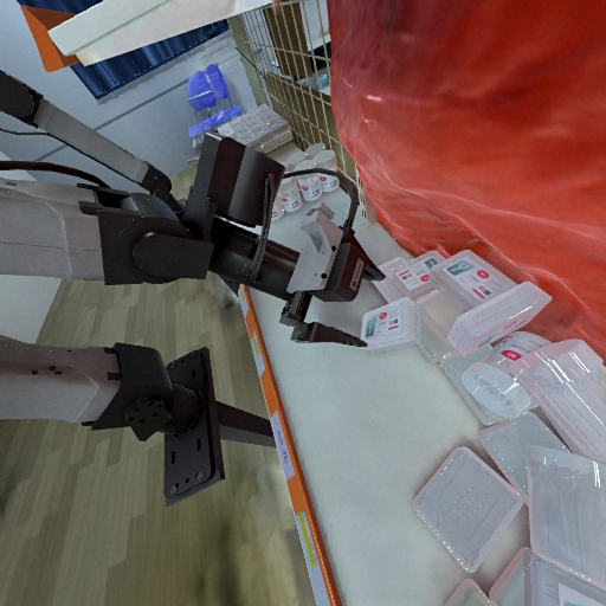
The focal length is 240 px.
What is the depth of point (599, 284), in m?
0.17
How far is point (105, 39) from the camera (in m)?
0.22
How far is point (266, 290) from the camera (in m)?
0.25
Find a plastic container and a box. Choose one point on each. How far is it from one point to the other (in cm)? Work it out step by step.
Plastic container: at (534, 452), depth ≈ 19.9 cm
Box: at (456, 494), depth ≈ 22.4 cm
Difference in the image plane ≈ 7.4 cm
Depth difference = 22.4 - 19.9 = 2.5 cm
Distance = √(difference in the image plane² + depth difference²) = √(7.4² + 2.5²) = 7.8 cm
